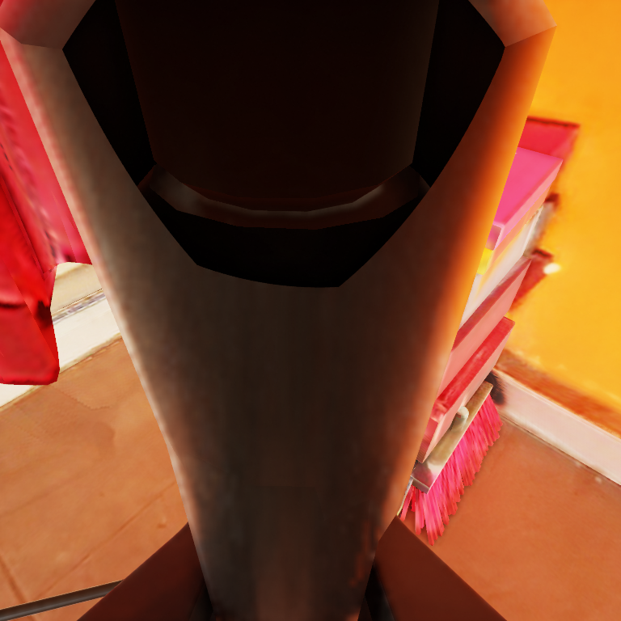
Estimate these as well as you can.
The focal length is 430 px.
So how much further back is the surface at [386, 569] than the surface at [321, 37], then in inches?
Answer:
1.7
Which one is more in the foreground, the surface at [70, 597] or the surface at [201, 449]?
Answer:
surface at [201, 449]
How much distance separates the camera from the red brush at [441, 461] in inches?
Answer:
26.6
